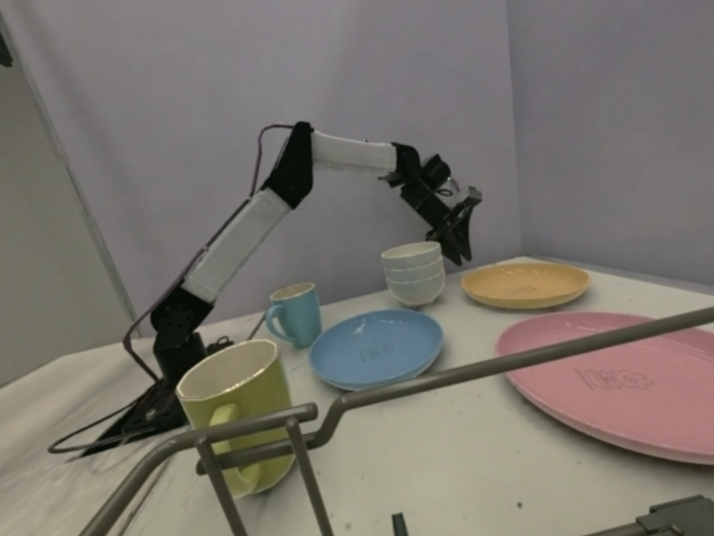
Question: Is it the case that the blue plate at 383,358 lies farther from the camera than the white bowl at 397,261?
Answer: no

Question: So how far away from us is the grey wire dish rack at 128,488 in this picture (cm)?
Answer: approximately 5.8 cm

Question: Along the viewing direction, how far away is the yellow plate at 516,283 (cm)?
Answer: approximately 51.6 cm

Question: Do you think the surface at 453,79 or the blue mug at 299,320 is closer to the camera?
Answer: the blue mug at 299,320

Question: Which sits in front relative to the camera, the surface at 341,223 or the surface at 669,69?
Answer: the surface at 669,69

